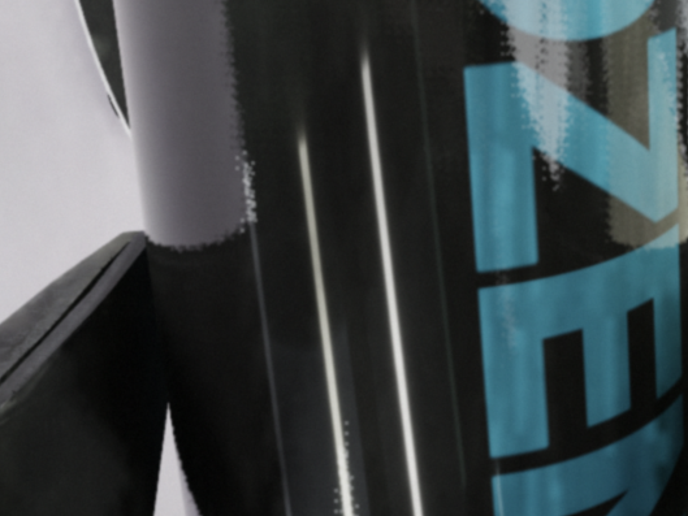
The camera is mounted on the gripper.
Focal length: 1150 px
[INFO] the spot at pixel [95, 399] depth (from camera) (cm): 12.3
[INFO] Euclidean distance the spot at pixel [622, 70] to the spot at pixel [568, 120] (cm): 0.8
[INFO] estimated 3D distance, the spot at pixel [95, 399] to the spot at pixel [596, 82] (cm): 6.1
